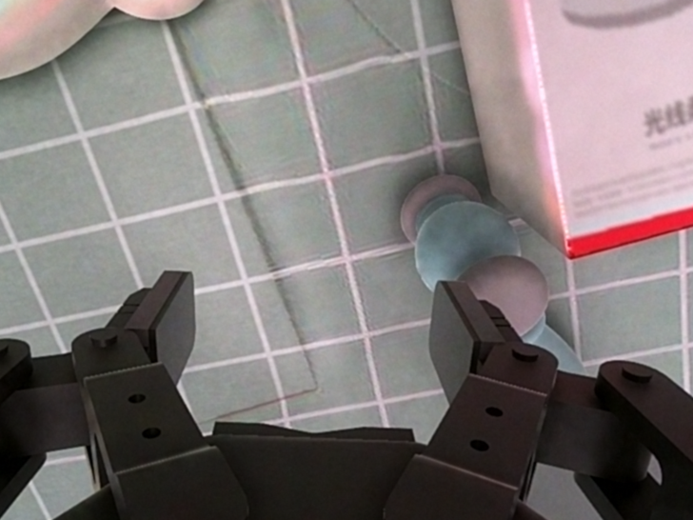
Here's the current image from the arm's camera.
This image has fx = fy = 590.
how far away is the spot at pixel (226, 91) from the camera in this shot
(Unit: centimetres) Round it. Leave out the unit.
24
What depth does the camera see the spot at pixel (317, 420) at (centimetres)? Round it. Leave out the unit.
29
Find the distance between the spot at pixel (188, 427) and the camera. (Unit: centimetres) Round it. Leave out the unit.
8
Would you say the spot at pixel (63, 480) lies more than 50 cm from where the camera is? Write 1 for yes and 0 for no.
0
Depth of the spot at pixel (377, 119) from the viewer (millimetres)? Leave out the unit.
242
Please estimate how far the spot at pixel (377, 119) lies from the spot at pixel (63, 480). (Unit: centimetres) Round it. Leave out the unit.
25
